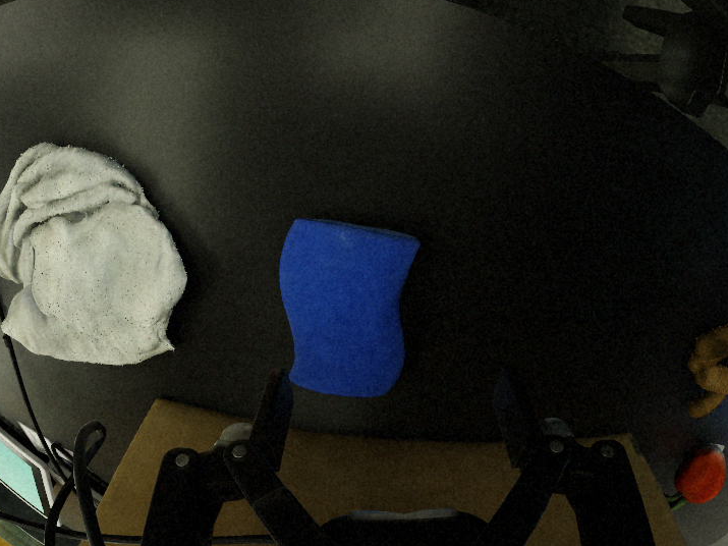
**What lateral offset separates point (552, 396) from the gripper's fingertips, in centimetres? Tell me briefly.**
Should be 13.2 centimetres right.

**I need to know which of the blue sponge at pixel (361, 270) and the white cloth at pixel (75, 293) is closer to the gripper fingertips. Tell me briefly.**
Nearer: the blue sponge

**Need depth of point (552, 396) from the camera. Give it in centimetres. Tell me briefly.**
Around 25.9 centimetres.

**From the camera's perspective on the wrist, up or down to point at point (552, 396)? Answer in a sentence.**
Move the hand down.

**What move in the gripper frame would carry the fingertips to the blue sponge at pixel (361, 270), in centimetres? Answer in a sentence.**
It's 1.6 centimetres left, 2.3 centimetres up and 4.4 centimetres forward.

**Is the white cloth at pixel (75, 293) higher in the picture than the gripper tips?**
Yes.

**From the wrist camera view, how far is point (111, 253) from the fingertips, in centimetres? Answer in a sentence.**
That's about 17.3 centimetres.

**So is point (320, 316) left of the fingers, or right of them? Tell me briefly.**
Should be left.

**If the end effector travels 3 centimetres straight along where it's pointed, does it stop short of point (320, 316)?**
Yes

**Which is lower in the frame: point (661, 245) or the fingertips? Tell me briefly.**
The fingertips are lower in the frame.

